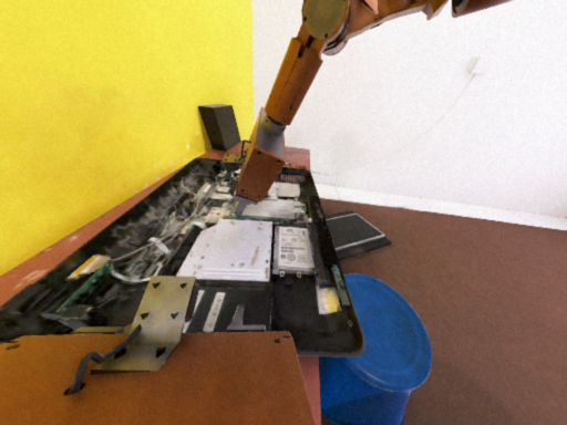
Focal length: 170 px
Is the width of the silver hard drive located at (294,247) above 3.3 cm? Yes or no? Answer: yes
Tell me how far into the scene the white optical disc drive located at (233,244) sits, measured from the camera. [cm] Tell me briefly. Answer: It's roughly 28.1 cm from the lens.
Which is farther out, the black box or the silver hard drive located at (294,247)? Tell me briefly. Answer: Probably the black box.
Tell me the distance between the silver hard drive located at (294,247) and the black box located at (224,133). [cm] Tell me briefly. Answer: Estimated: 63.2 cm.
